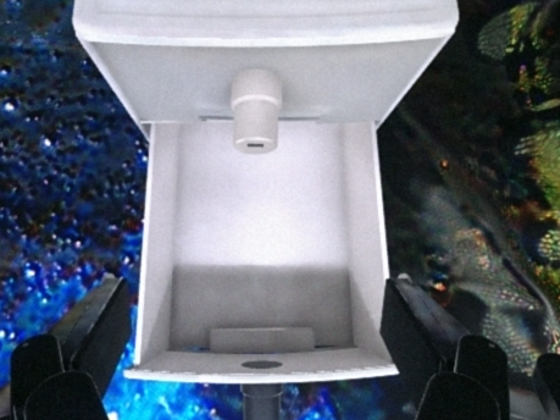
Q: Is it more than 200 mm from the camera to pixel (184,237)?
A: Yes.
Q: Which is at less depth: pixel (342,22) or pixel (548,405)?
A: Pixel (548,405).
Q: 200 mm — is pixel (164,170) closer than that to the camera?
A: No.
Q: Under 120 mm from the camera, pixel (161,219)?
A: No.
